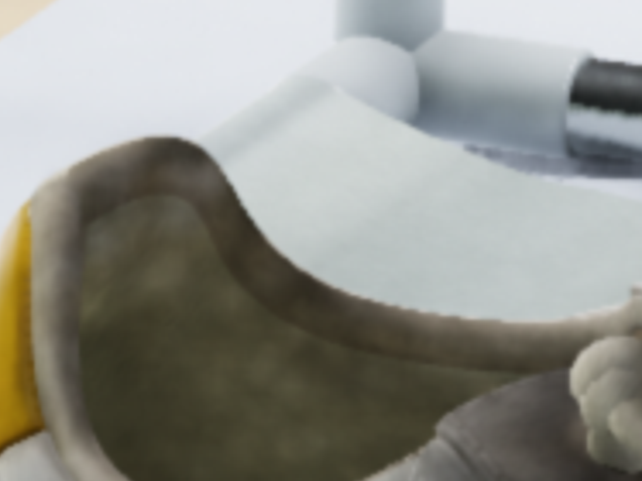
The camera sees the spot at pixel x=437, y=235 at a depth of 0.75 m.
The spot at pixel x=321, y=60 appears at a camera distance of 0.79 m.
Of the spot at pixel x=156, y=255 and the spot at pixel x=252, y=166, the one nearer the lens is the spot at pixel x=156, y=255.
